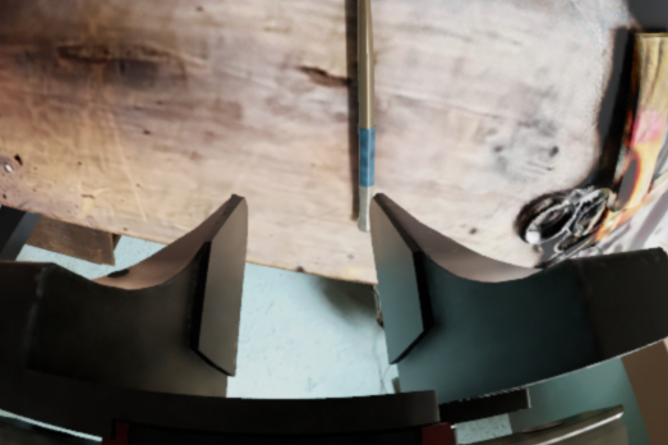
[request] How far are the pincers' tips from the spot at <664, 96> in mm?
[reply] about 263 mm
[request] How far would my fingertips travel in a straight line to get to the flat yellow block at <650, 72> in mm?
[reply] about 242 mm
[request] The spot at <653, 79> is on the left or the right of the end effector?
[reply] right
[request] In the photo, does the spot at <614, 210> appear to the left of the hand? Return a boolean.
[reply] false
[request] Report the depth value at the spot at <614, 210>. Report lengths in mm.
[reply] about 230 mm
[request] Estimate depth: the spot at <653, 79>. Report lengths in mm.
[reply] about 167 mm
